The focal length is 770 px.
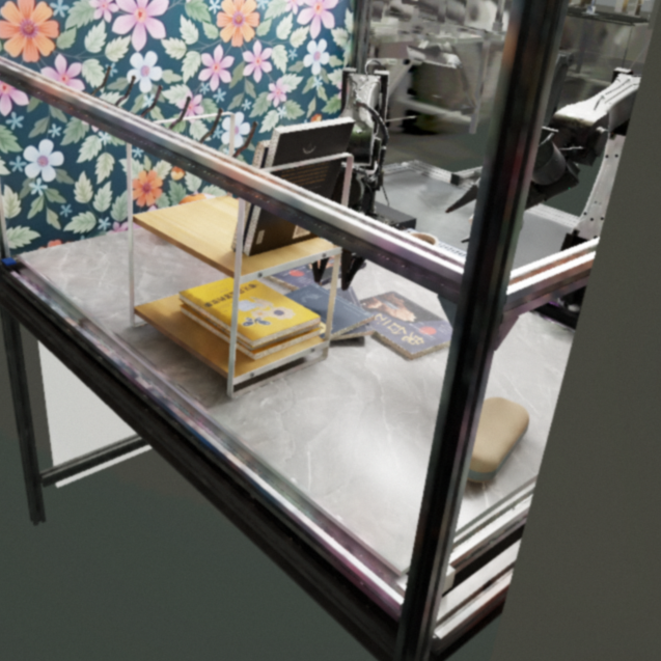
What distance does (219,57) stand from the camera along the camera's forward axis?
1822 mm

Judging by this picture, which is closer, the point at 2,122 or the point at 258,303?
the point at 258,303

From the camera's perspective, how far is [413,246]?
734 mm

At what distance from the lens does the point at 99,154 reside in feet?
5.615

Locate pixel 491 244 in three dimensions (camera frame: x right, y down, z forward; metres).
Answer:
(0.132, -0.071, 0.632)

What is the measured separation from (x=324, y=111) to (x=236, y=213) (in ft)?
2.969

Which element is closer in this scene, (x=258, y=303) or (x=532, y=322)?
(x=258, y=303)

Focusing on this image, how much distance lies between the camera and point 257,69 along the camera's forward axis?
1.908 meters

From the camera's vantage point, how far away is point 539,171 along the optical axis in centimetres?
113.8

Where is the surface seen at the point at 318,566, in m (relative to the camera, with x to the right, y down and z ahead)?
(-0.016, 0.305, 0.995)

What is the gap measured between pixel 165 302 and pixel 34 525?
92.8 cm

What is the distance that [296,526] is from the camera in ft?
3.299

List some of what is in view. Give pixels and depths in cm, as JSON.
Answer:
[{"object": "black book", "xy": [339, 130], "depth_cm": 110.1}, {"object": "wooden shelf", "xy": [217, 220], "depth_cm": 127.5}]

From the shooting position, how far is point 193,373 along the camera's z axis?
1.250m

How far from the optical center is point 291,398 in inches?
47.33

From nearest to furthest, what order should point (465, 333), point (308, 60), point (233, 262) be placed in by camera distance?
point (465, 333) < point (233, 262) < point (308, 60)

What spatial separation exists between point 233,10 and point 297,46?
216 millimetres

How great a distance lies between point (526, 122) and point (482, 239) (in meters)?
0.105
